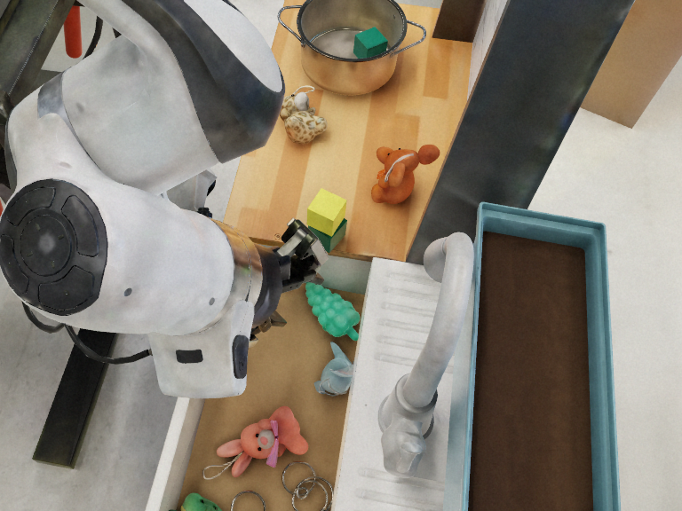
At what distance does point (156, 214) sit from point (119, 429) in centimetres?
88.9

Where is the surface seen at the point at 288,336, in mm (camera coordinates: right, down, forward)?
(-60, 91, 742)

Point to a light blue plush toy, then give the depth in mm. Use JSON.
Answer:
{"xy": [341, 368], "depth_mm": 703}

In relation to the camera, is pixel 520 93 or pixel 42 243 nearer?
pixel 42 243

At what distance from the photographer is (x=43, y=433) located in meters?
1.097

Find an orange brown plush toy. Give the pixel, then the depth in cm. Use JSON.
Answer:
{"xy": [388, 187], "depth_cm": 70.6}

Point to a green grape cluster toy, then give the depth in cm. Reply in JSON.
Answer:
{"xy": [339, 325], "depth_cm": 72.1}

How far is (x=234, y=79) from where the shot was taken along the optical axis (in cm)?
36.3

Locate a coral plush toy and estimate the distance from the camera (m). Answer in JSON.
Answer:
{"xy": [260, 434], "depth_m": 0.646}

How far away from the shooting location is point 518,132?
0.503 m

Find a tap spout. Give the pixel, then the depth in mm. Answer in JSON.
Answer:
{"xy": [441, 344], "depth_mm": 442}

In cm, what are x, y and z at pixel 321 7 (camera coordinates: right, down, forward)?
(-2.5, -30.5, 81.3)

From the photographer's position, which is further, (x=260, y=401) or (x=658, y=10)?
(x=658, y=10)

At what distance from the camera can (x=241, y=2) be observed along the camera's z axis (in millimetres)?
1712

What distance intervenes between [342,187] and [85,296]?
0.432 m

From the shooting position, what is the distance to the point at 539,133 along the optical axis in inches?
19.70

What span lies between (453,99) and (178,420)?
1.606 ft

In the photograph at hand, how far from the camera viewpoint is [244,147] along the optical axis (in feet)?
1.301

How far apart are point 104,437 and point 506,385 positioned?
0.874 meters

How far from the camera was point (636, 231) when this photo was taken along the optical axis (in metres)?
1.433

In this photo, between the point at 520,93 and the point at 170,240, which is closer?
the point at 170,240

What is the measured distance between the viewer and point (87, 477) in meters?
1.099

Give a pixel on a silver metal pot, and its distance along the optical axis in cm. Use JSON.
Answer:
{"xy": [329, 51], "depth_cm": 83.4}
